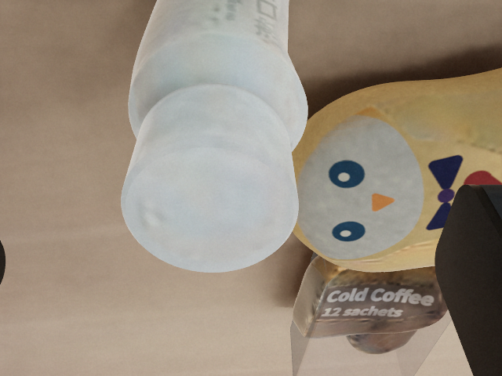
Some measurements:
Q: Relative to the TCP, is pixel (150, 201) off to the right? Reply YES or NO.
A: NO.
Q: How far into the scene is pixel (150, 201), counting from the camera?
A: Around 9.7 cm.
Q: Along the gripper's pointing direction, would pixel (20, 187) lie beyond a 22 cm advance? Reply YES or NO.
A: NO.
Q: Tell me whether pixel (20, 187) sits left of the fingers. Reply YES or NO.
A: YES.
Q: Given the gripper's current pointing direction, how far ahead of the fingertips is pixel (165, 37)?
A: Around 5.3 cm.
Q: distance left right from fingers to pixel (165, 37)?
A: Left: 1.6 cm.
